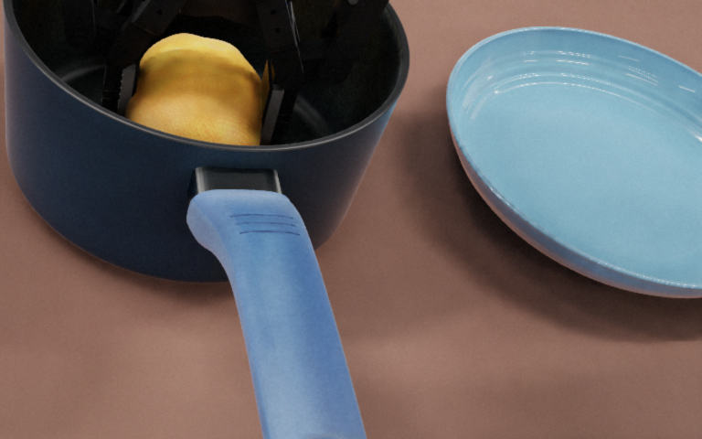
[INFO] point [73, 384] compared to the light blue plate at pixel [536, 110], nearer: Point [73, 384]
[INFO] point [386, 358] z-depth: 0.489 m
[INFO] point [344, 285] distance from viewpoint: 0.513 m
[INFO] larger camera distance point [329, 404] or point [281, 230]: Point [281, 230]
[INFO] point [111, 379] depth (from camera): 0.446 m
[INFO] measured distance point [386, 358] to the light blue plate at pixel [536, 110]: 0.210 m
